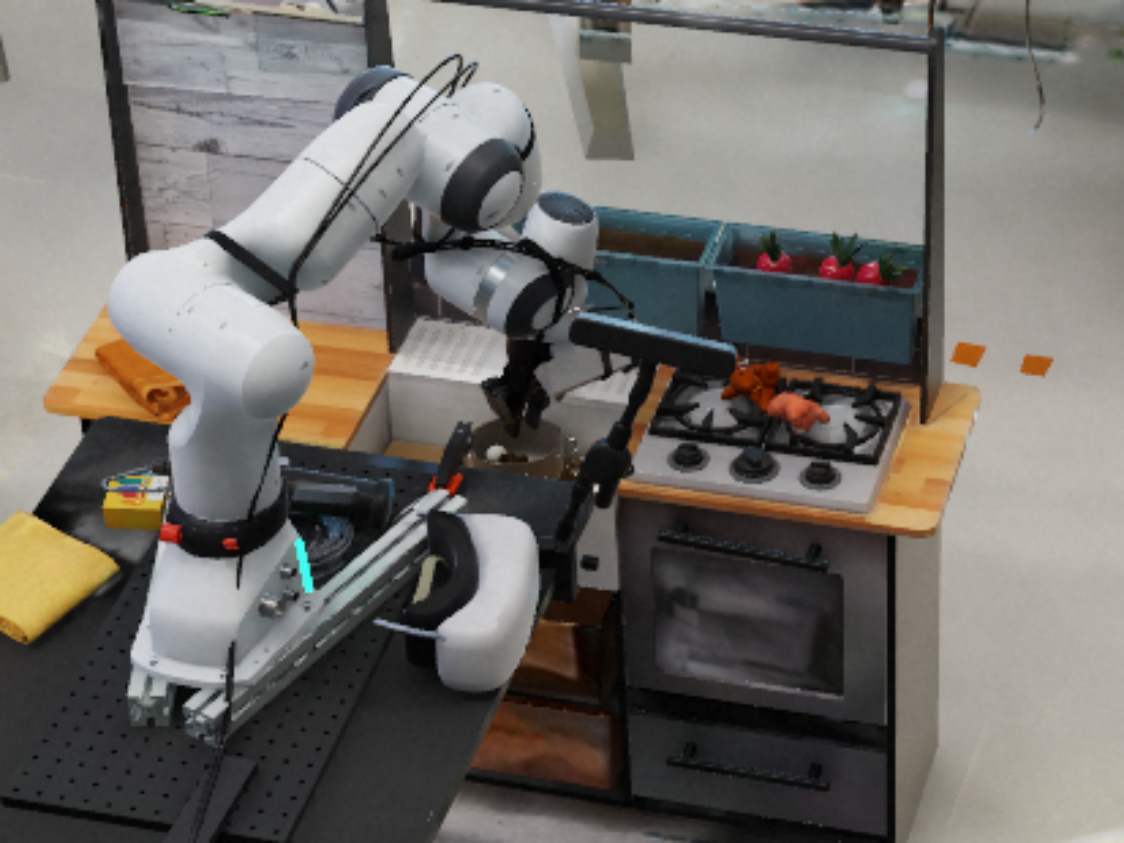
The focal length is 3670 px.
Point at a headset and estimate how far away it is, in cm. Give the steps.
Location: (491, 566)
Edge pixels: (419, 577), (533, 622)
Span in the image = √((533 − 419)² + (622 − 577)²) = 123 px
True span ≈ 13.0 cm
Distance = focal length × true span / span in the image = 3670 × 13.0 / 123 = 387.9 cm
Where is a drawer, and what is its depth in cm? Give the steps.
Location: (798, 768)
Edge pixels: (629, 750), (886, 792)
Span in the image = √((886 − 629)² + (792 − 750)²) = 260 px
True span ≈ 32.8 cm
Distance = focal length × true span / span in the image = 3670 × 32.8 / 260 = 463.0 cm
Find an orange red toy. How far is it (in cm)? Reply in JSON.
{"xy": [752, 379], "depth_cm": 436.8}
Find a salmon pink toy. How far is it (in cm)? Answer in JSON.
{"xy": [806, 420], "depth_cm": 432.0}
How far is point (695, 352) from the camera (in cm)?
377.1
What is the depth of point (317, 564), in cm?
395.9
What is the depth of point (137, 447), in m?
4.192
